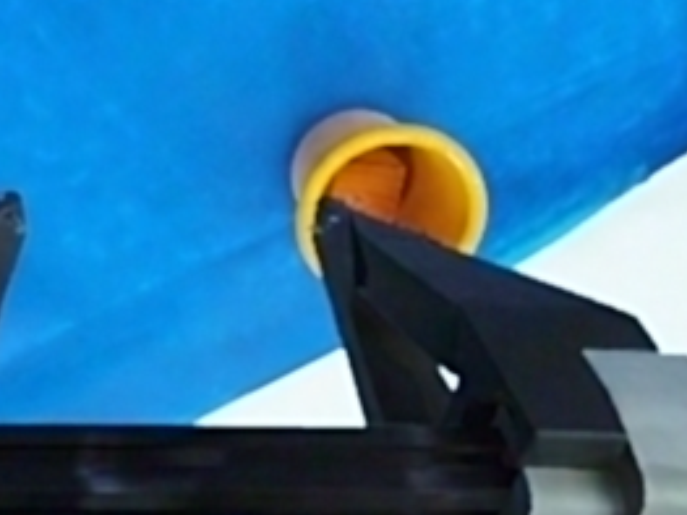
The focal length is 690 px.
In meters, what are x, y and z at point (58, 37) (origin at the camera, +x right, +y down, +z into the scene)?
(-0.109, -0.084, 0.241)

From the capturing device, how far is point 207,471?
85 millimetres

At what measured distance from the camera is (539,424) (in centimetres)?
8.7

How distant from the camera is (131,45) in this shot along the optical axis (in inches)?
9.80

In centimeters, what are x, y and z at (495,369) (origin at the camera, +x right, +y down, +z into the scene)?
(1.7, 1.3, 9.4)

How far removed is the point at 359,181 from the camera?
0.26m

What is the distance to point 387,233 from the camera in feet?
0.45

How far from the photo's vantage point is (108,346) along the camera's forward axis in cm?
29.6

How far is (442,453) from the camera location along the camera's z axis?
3.83 inches

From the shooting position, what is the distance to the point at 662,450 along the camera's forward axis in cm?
9.0

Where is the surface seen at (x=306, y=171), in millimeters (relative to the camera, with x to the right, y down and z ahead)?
(-15, -31, 244)

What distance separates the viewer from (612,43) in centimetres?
29.0
